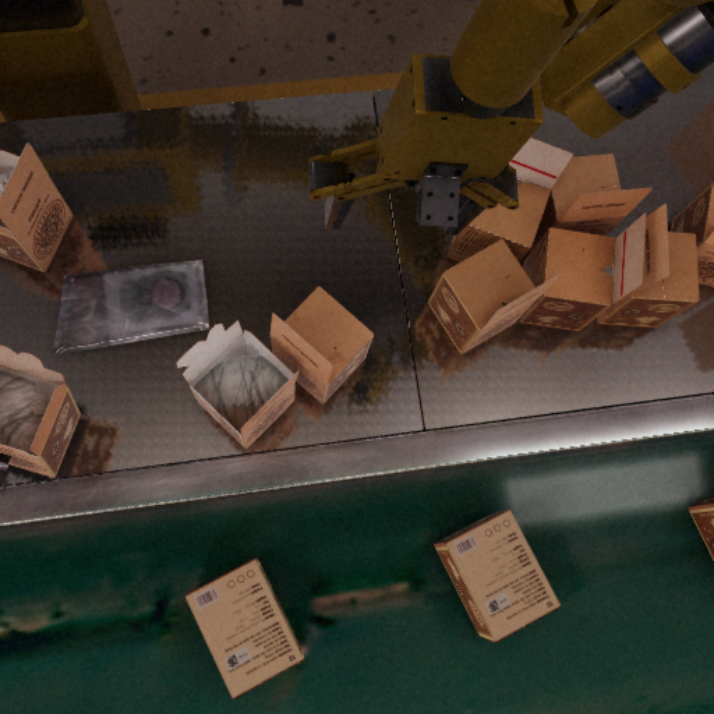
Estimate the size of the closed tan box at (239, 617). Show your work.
Actual size: about 10.4 cm
Edges: (219, 577), (270, 679)
Apparent size = sqrt((270 - 219)^2 + (679 - 577)^2) = 114 px
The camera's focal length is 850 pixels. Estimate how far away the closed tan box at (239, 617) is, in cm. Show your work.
Depth = focal length * actual size / apparent size = 850 * 10.4 / 114 = 77.5 cm
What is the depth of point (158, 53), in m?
1.82
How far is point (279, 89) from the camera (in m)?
1.82
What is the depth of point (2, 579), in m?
0.85
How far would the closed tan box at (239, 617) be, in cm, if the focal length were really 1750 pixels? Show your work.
Depth = focal length * actual size / apparent size = 1750 * 10.4 / 114 = 159.6 cm
